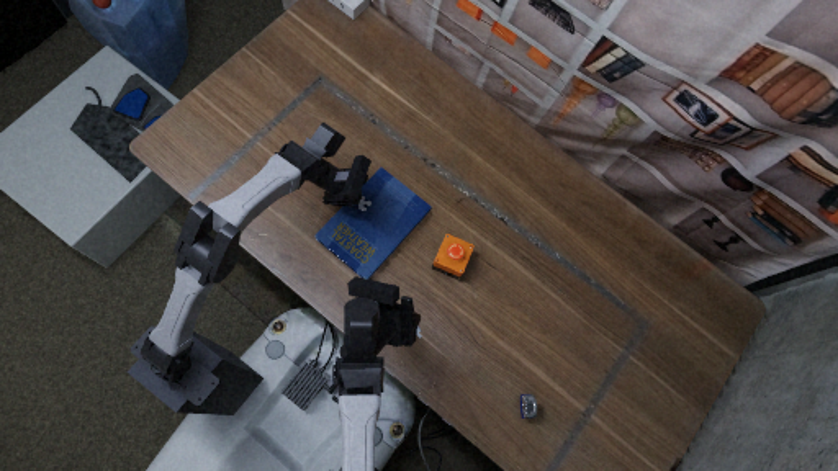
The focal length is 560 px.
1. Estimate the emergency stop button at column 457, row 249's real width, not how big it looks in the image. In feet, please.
0.2
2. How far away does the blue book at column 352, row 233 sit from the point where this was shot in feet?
4.4
